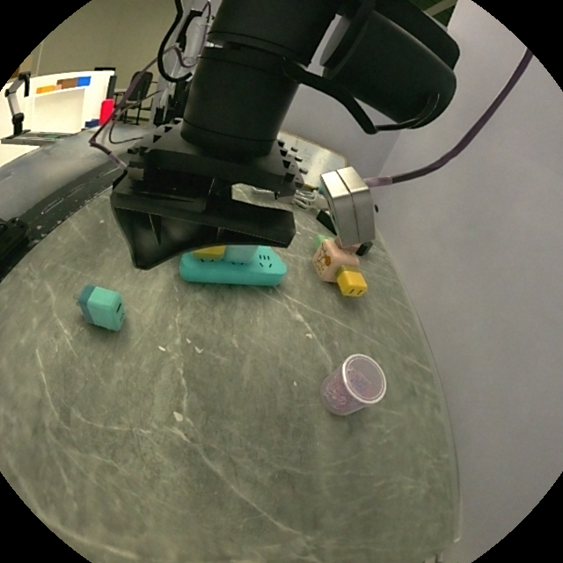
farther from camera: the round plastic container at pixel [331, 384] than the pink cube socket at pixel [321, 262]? no
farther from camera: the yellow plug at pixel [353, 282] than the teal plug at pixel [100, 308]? yes
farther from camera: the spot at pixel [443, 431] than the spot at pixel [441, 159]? yes
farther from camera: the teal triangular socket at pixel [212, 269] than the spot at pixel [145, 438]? yes
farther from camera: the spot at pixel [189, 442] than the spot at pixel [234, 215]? yes
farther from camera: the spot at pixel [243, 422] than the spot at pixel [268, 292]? no
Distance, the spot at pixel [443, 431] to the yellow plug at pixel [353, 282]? 297 mm
